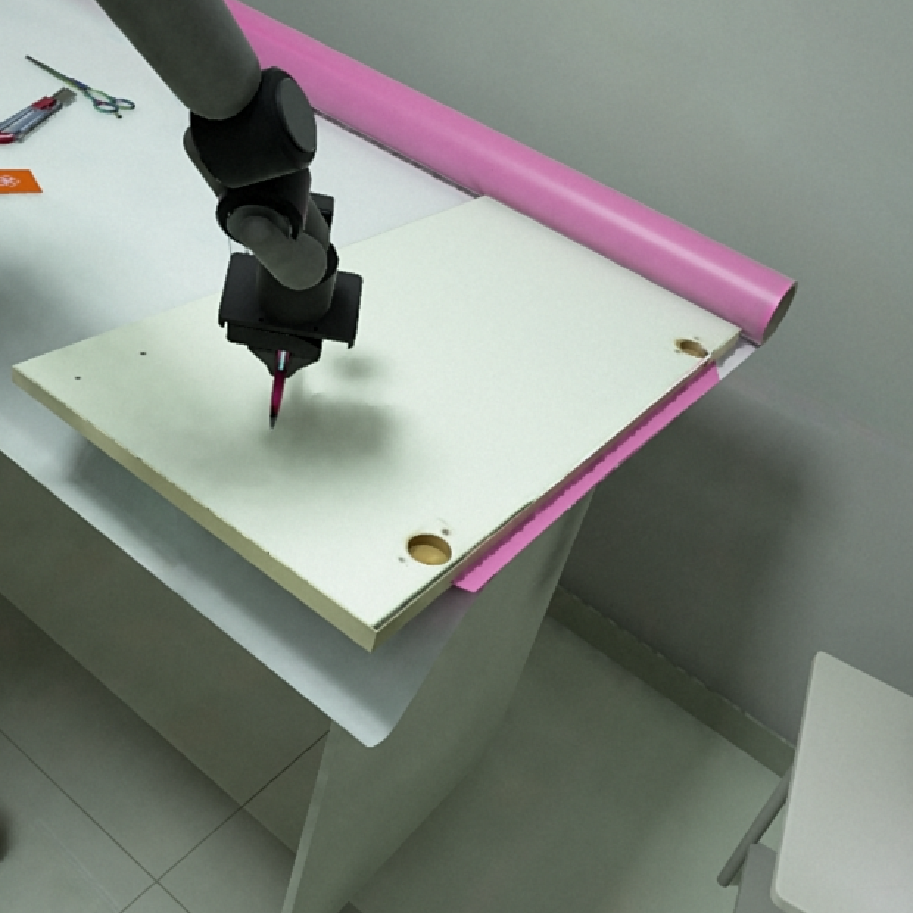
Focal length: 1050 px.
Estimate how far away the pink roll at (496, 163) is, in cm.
136.2
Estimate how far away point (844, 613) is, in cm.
169.0
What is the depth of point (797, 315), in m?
1.558
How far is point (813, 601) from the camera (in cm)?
171.4
